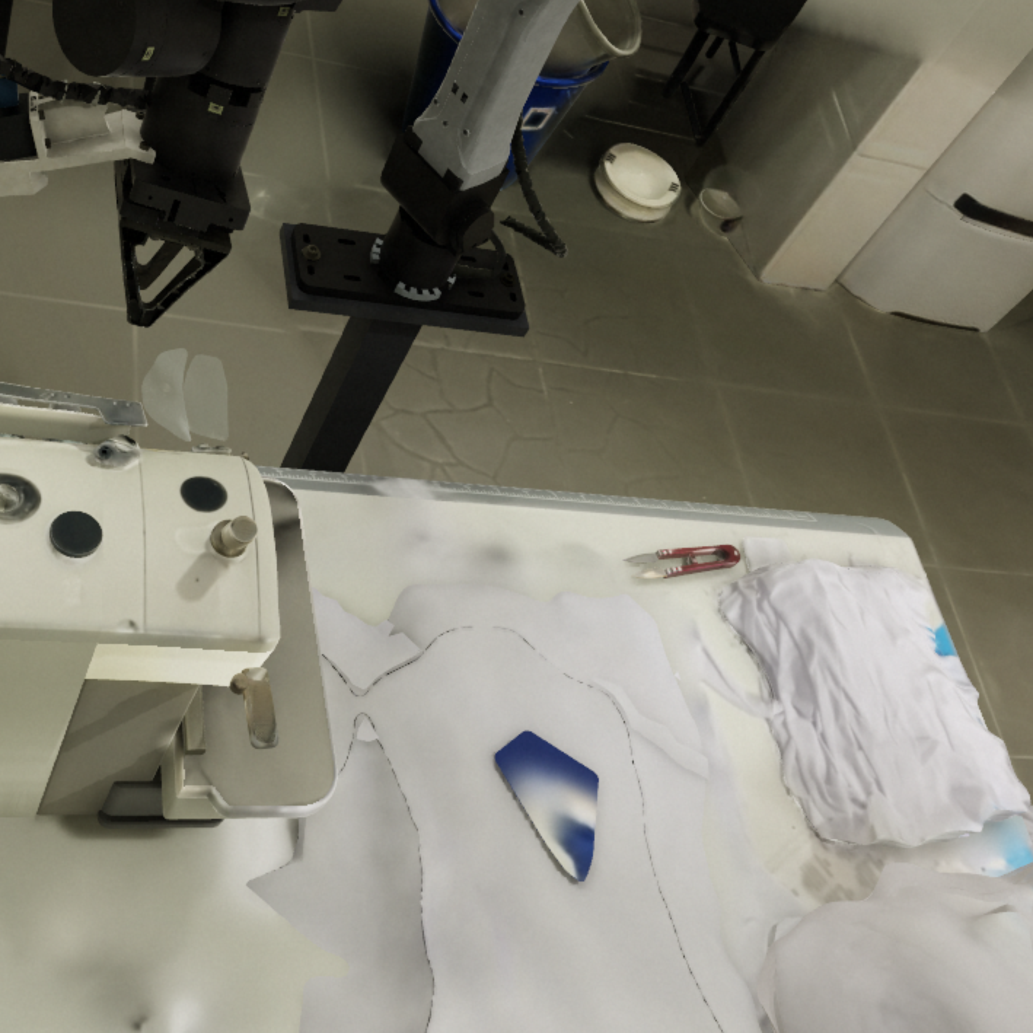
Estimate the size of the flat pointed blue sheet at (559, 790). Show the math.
Physical span ~ 8.7 cm
Opposite edges: (522, 731), (594, 846)
Span in pixels = sqrt((594 - 522)**2 + (846 - 731)**2) = 136 px
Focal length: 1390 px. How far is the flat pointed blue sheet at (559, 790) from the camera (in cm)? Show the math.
Depth = focal length * physical span / span in pixels = 1390 * 8.7 / 136 = 88.9 cm
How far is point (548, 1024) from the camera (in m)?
0.830
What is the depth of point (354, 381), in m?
1.242
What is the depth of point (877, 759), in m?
1.023
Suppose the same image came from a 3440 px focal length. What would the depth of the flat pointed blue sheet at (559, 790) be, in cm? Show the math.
Depth = focal length * physical span / span in pixels = 3440 * 8.7 / 136 = 220.1 cm
